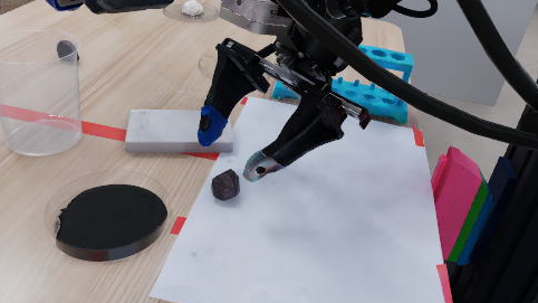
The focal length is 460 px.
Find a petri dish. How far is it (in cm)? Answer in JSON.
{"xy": [107, 215], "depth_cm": 36.1}
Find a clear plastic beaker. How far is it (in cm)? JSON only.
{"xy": [47, 112], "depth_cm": 39.3}
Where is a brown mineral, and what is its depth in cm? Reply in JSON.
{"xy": [230, 185], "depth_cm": 39.0}
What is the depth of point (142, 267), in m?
0.325
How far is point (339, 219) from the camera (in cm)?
39.6
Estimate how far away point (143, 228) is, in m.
0.354
